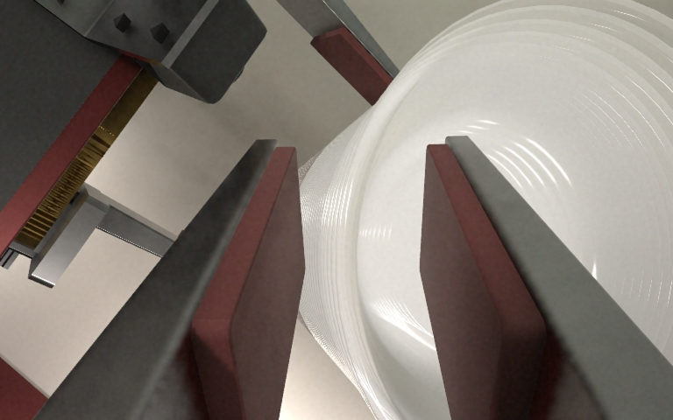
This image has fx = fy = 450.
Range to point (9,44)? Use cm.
10.4 cm
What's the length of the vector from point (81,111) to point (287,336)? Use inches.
3.5 in
